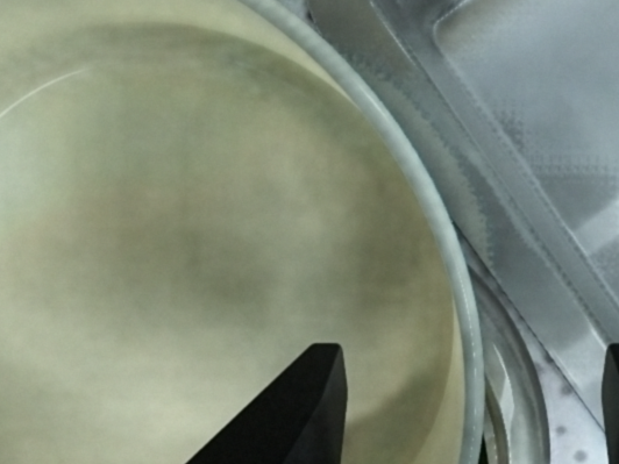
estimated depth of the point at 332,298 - 15.8 cm
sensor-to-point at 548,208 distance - 23.1 cm
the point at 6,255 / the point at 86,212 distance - 1.9 cm
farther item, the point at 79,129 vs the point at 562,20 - The point at 562,20
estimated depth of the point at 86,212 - 16.7 cm
